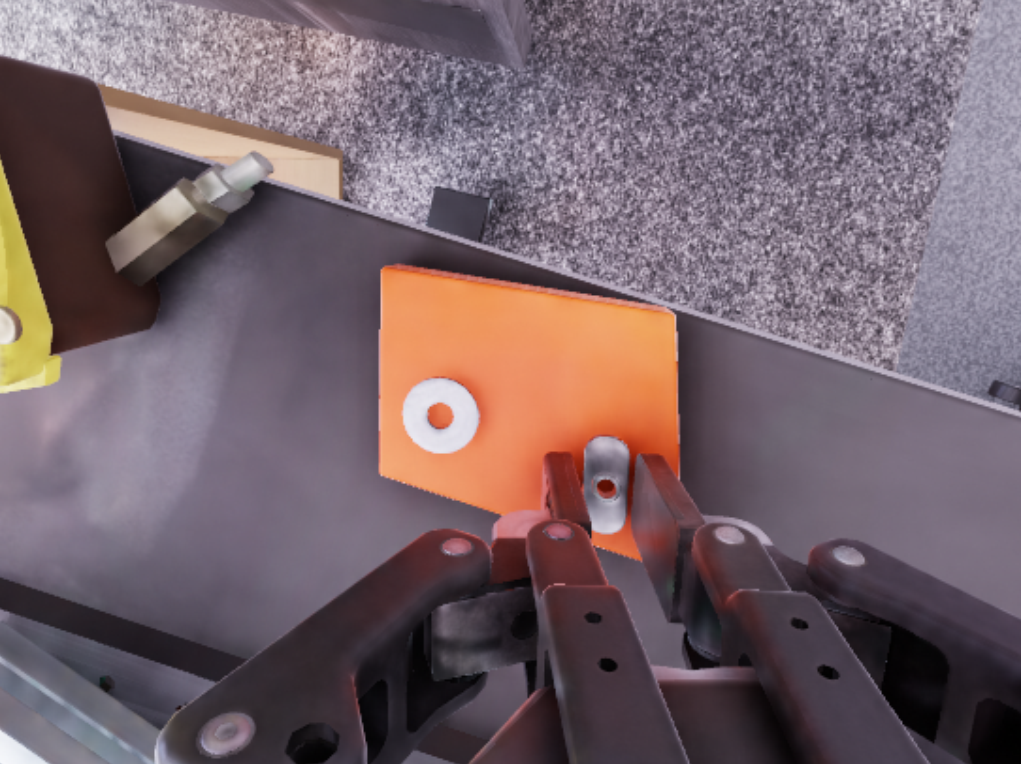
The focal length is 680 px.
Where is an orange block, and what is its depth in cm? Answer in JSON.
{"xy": [581, 369], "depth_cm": 16.7}
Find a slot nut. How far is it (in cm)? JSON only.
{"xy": [609, 518], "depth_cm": 16.8}
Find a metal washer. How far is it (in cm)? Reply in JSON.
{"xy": [443, 435], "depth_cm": 17.1}
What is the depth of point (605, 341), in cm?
16.5
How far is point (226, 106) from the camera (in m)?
1.014
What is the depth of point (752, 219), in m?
0.939
